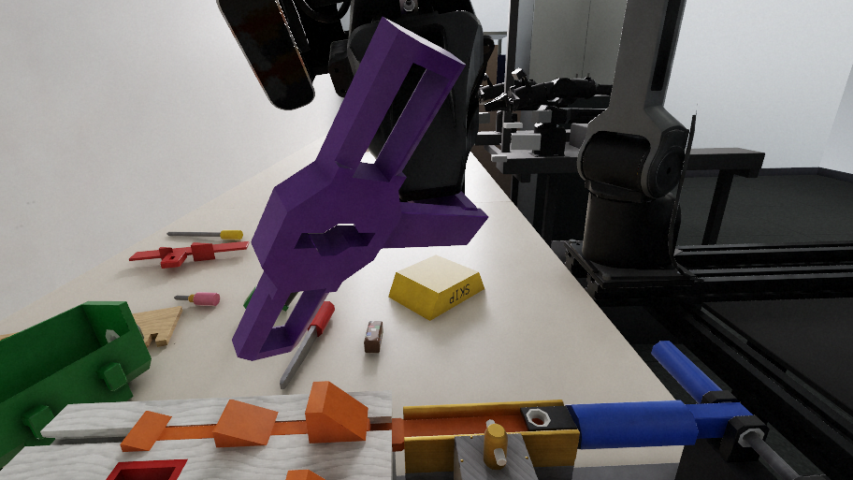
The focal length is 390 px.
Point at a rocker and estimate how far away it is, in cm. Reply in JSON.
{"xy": [304, 242], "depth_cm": 8.9}
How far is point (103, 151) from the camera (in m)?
0.603
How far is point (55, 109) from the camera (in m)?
0.524
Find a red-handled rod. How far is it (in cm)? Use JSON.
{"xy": [297, 357], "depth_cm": 35.5}
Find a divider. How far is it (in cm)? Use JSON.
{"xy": [166, 256], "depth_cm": 56.4}
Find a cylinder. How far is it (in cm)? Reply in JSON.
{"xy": [590, 417], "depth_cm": 19.1}
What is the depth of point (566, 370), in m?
0.348
